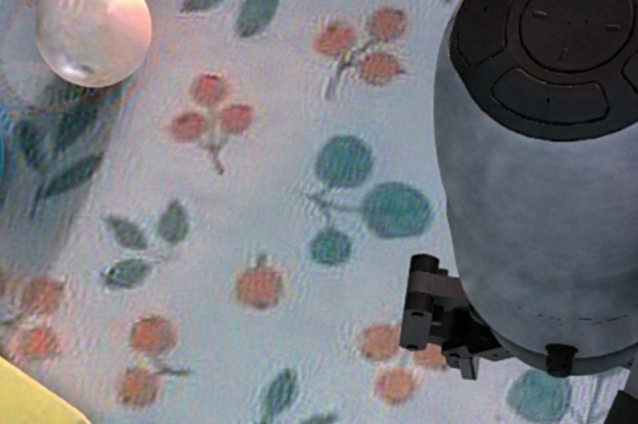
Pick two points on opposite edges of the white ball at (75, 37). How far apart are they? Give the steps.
True size: about 6.1 cm
Endpoints: (35, 37), (150, 37)
Apparent size = 150 - 35 = 115 px
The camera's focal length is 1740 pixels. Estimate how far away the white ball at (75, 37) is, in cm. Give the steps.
Distance = focal length * true size / apparent size = 1740 * 6.1 / 115 = 92.3 cm
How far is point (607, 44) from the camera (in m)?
0.471
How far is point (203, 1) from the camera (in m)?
0.955
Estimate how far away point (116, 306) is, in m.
0.916
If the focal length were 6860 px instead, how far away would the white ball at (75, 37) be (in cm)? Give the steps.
Distance = focal length * true size / apparent size = 6860 * 6.1 / 115 = 363.9 cm
